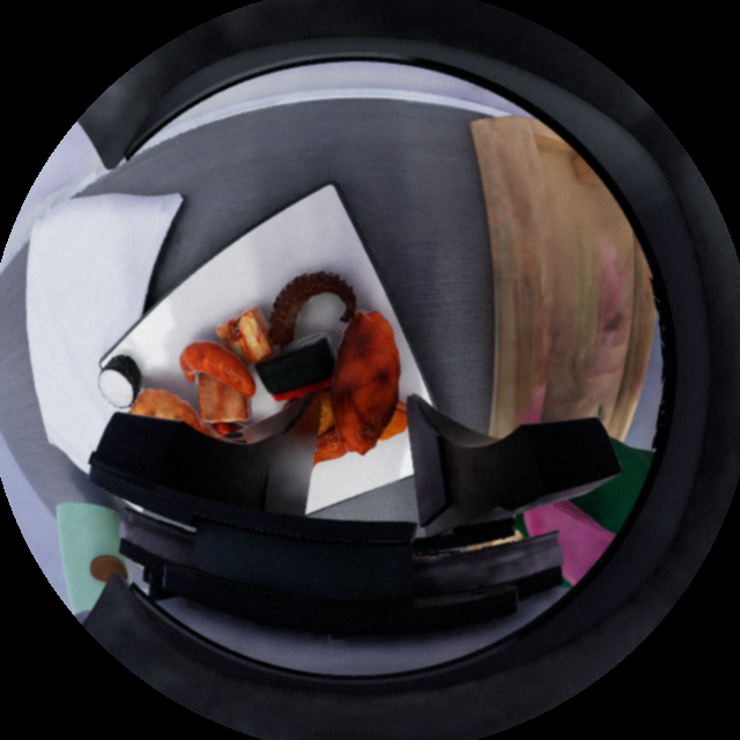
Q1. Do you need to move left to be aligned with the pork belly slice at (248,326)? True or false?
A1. True.

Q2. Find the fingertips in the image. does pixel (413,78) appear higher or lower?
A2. Pixel (413,78) is higher in the image.

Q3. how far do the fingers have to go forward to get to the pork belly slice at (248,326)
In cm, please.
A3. 2.5 centimetres in the pointing direction.

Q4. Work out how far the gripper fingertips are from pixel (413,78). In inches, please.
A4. Estimated at 9.8 inches.

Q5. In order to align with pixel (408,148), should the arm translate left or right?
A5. My answer: right.

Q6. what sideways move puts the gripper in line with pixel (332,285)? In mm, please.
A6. It comes to 17 millimetres left.

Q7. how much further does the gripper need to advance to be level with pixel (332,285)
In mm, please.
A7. Estimated 38 millimetres.

